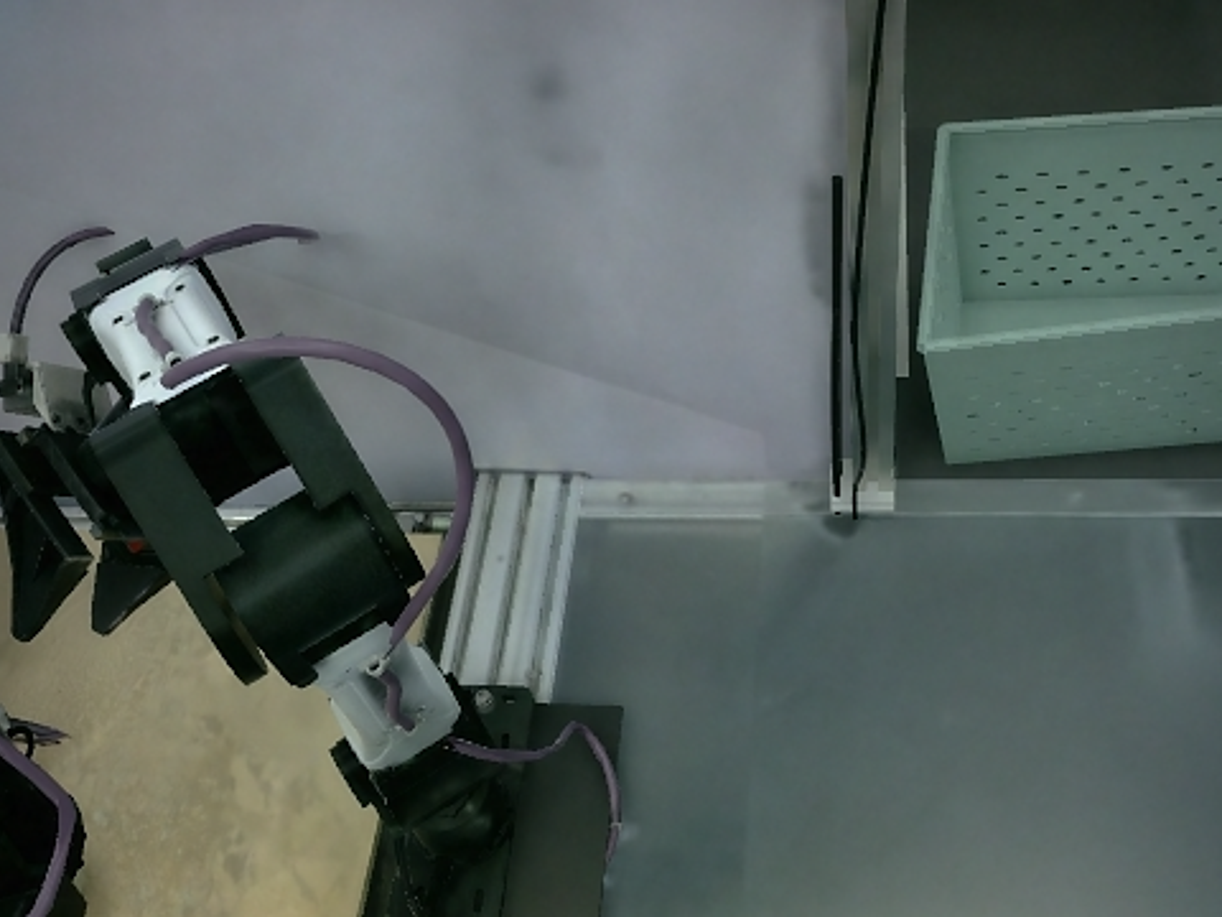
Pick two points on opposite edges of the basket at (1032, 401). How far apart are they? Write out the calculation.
Actual size ≈ 25.5 cm
Edge pixels: (1151, 109), (1172, 445)
Size in pixels = √((1172 − 1151)² + (445 − 109)²) = 337 px
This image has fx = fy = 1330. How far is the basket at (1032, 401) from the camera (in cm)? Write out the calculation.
Distance from the camera = focal length × actual size ÷ size in pixels = 1330 × 25.5 ÷ 337 = 100.6 cm
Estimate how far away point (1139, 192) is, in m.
1.06
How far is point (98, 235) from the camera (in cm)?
89.7
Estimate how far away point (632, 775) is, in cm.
91.5
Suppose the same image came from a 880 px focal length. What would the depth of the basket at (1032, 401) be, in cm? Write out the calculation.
Distance from the camera = focal length × actual size ÷ size in pixels = 880 × 25.5 ÷ 337 = 66.6 cm
